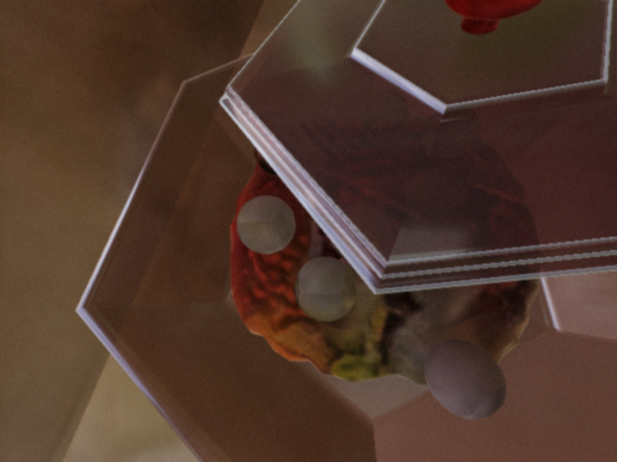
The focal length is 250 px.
Say how far the sweet at (457, 366) is from the point at (273, 321). 3.0 inches
Could you estimate how far the point at (269, 237) is from the camera? 4.1 inches
Looking at this photo, what's the depth of the sweet at (457, 366)? 3.5 inches
How far does the point at (273, 321) lie from the point of view of this shot? 4.7 inches
Check whether the point at (345, 327) lies at a greater depth than the point at (255, 150). Return a boolean. false
From the point at (291, 358), how far is the point at (255, 150)? 4.2 inches
From the viewpoint of this shot, is the point at (354, 295) under 2 inches away? Return a boolean. false
Based on this photo, what's the distance between the point at (359, 372) and the point at (269, 237)? 2.8 inches
